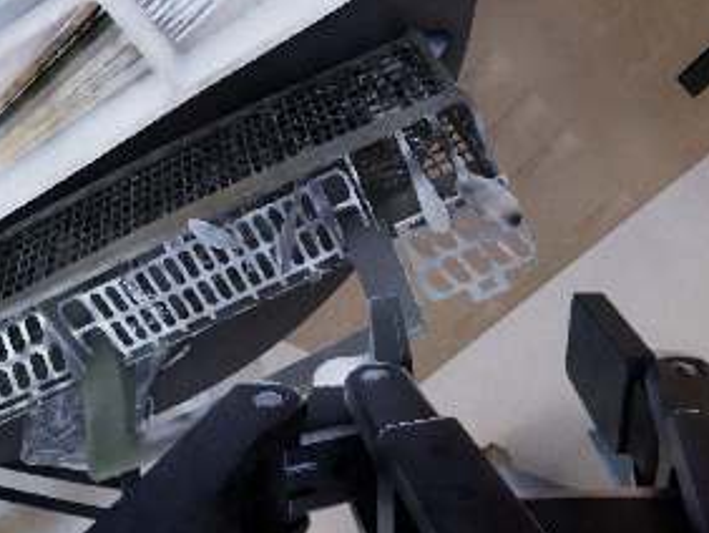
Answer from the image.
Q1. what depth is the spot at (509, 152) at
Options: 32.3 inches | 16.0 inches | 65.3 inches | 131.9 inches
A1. 65.3 inches

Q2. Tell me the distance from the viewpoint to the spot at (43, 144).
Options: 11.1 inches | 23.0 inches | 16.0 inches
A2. 23.0 inches

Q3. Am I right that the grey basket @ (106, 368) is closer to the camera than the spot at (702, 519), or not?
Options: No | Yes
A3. No

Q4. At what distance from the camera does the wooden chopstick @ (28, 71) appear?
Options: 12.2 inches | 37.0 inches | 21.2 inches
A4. 21.2 inches

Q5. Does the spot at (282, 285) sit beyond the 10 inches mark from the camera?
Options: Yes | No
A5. Yes

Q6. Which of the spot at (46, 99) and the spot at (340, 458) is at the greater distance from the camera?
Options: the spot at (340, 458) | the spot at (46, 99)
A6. the spot at (46, 99)

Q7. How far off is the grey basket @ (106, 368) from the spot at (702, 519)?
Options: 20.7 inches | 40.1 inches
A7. 20.7 inches

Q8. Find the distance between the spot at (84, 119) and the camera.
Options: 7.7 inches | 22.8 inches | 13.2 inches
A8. 22.8 inches

